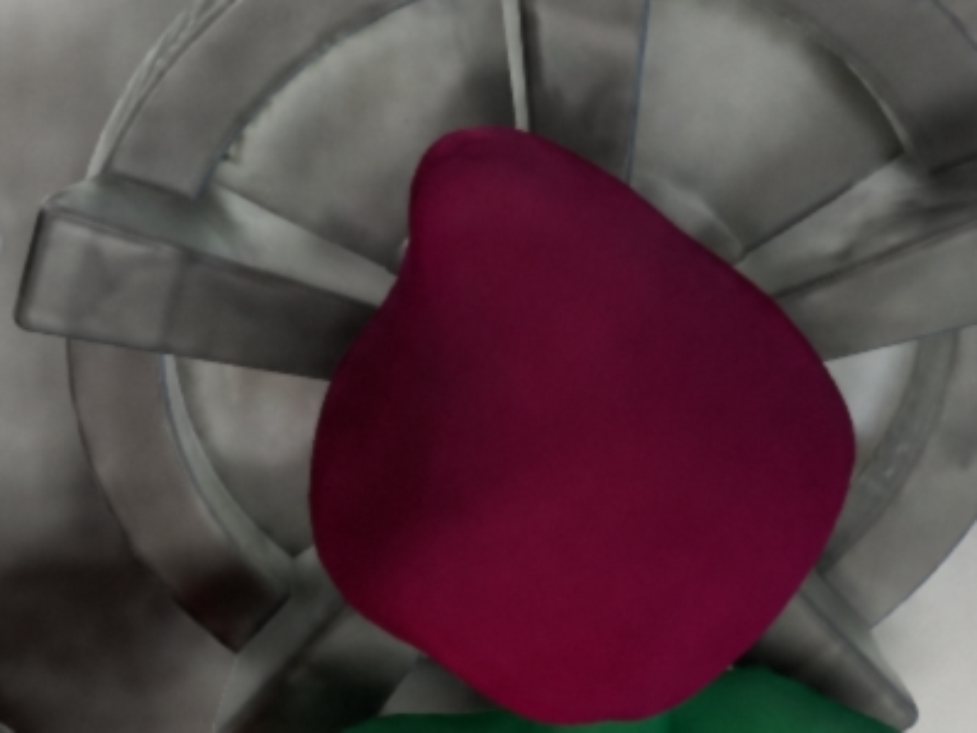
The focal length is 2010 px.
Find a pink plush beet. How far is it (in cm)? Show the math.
Pixel: (580, 489)
Edge pixels: (313, 427), (857, 427)
Span in pixels = 857 − 313 = 544 px
Actual span ≈ 6.2 cm
Depth = focal length × actual span / span in pixels = 2010 × 6.2 / 544 = 22.9 cm
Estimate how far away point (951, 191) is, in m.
0.249
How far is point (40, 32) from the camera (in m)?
0.258
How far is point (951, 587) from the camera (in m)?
0.294
